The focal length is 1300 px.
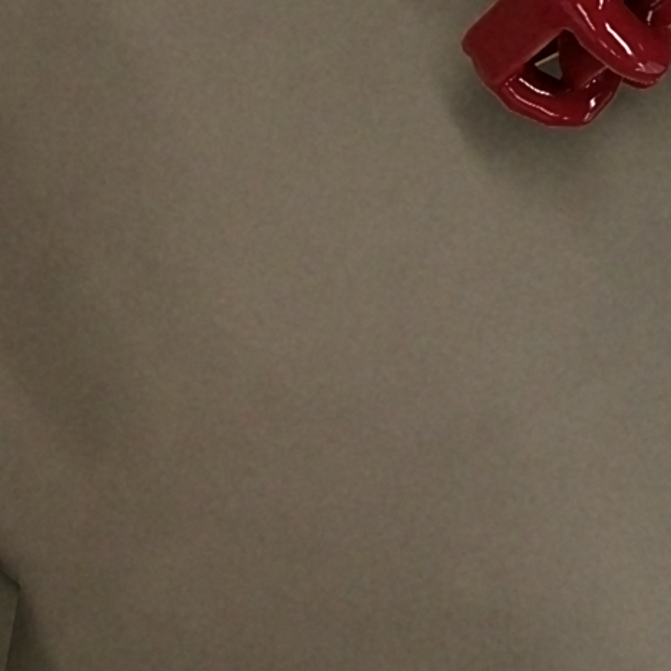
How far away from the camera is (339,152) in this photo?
0.621 ft

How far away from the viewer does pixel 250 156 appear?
188mm

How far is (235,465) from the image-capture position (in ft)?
0.664

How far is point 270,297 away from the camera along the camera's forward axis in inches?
7.66

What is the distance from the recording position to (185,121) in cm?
18.5

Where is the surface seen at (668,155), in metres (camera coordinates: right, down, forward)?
(0.047, -0.026, 0.196)

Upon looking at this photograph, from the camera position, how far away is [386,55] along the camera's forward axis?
186mm

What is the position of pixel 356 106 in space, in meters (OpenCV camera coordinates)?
(0.003, -0.032, 0.188)

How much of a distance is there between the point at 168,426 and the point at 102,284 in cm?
2.5

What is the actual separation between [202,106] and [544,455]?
76 mm

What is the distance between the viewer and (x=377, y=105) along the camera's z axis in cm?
18.8

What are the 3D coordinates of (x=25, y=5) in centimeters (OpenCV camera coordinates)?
(-4.2, -4.5, 17.7)

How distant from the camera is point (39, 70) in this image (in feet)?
0.591

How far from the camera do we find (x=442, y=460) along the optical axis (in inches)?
8.13
